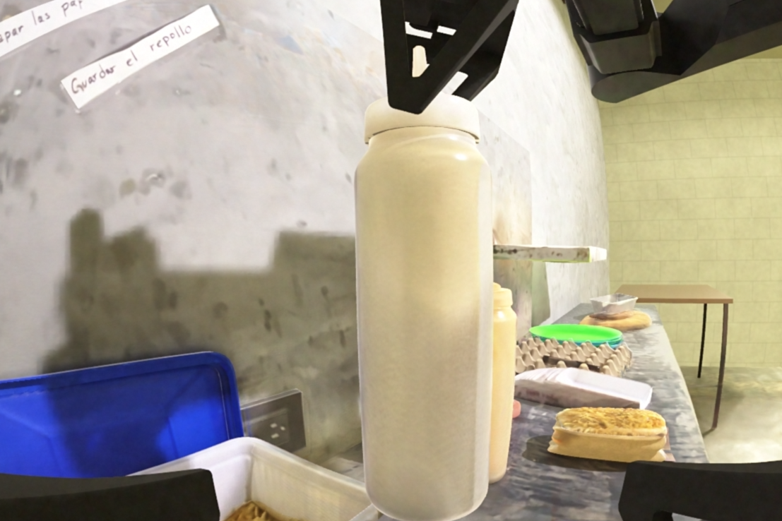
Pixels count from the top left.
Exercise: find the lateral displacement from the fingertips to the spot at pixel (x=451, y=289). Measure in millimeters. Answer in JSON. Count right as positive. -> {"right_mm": 15}
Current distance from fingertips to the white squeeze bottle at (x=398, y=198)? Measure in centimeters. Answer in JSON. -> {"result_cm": 12}
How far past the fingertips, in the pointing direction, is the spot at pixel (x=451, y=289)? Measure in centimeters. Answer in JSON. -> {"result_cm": 9}
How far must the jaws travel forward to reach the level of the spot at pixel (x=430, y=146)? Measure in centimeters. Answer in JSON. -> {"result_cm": 9}
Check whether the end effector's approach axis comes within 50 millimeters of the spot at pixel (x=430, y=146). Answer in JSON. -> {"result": false}
